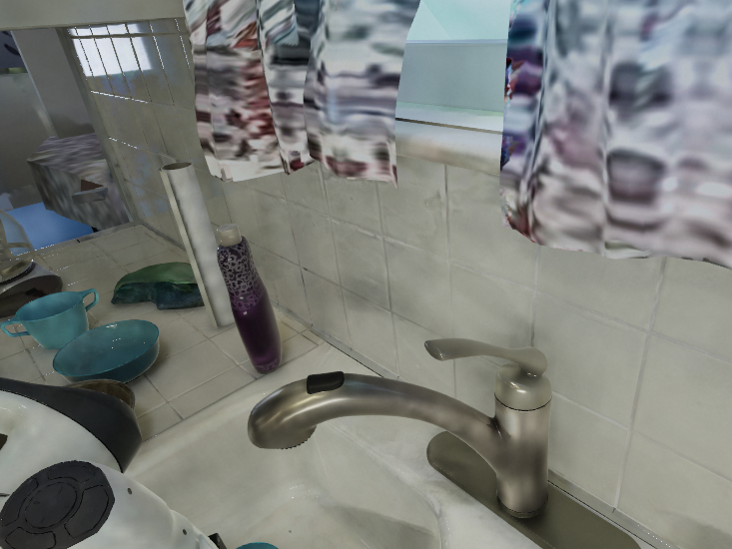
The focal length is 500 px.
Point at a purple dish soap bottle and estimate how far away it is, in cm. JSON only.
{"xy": [245, 304], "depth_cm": 69.3}
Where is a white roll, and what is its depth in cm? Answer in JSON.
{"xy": [202, 231], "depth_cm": 80.2}
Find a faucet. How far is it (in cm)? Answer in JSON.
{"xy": [515, 438], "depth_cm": 45.8}
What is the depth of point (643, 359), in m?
0.424
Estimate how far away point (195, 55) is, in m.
0.520
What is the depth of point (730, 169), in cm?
28.2
